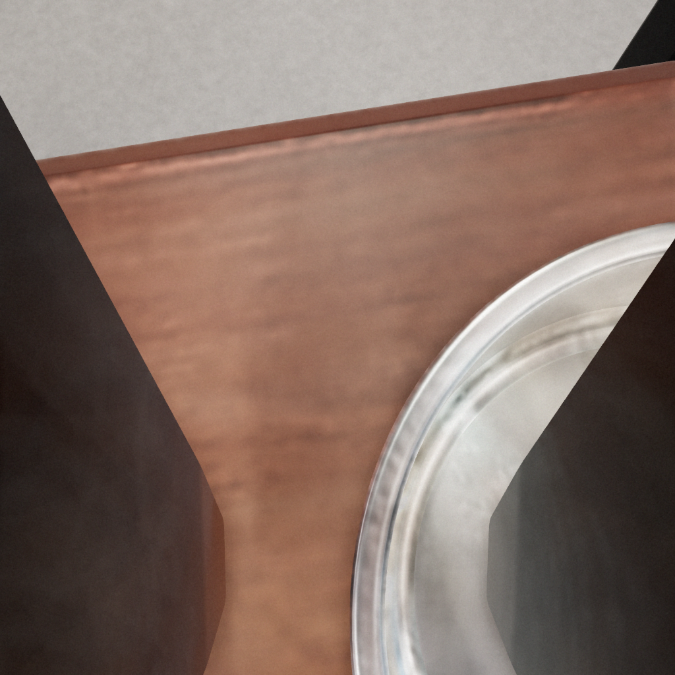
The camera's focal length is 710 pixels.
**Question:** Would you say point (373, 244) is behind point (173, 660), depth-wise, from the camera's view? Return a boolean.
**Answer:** True

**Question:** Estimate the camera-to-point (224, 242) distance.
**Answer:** 121 millimeters

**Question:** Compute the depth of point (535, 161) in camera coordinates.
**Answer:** 125 millimeters

